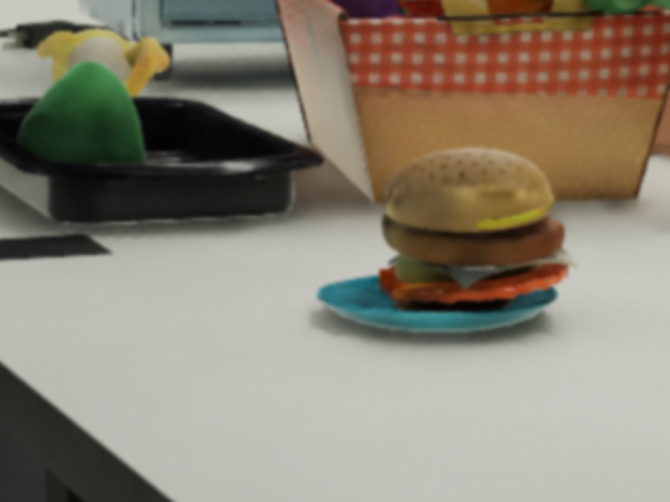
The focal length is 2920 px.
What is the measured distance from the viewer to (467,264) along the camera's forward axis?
3.831 feet

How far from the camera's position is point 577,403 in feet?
3.488

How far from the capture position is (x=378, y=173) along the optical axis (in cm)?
146.1

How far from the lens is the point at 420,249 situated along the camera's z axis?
3.846ft

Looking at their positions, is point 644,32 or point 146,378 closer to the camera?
point 146,378

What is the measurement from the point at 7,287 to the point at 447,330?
20.7 centimetres

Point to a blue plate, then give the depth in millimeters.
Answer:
(353, 305), 1172 millimeters

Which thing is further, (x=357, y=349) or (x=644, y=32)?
(x=644, y=32)

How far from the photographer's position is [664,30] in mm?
1454

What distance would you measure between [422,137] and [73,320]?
0.313m

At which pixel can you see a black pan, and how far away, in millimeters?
[200, 166], 1388 millimeters

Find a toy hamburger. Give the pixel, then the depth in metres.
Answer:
[461,237], 1.168 metres

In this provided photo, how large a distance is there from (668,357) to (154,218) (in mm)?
352

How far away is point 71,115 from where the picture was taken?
1.454 metres

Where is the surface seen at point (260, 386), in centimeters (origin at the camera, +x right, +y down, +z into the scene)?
(-2.8, 5.0, 108.4)

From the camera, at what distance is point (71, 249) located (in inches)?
52.89

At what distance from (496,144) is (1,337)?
38.0 centimetres

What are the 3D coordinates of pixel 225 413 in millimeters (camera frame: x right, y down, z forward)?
(-39, 58, 1043)

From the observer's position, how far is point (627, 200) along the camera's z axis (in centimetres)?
149.1

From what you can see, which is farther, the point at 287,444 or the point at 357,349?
the point at 357,349
